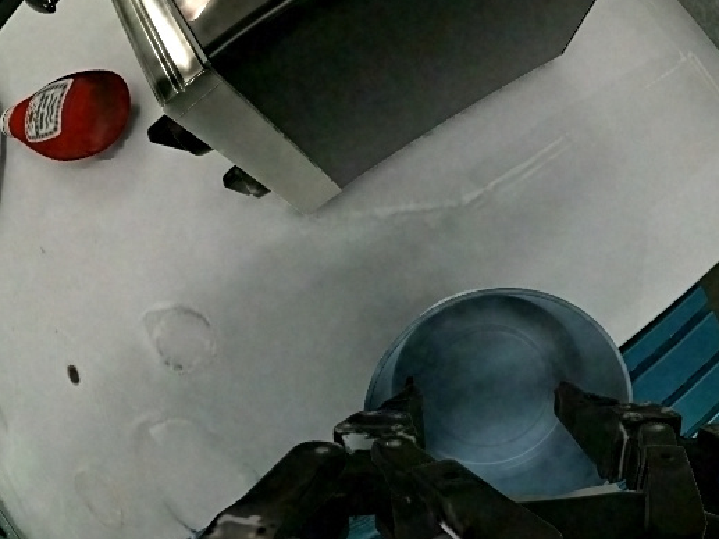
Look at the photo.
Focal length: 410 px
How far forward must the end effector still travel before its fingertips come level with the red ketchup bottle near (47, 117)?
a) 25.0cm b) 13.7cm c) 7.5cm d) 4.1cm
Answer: d) 4.1cm
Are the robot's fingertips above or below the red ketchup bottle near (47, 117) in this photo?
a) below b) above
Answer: a) below
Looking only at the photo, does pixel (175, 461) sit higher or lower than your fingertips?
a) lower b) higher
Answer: a) lower
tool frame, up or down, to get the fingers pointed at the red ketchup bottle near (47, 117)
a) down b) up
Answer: b) up
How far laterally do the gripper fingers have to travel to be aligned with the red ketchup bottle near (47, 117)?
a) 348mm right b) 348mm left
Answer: b) 348mm left
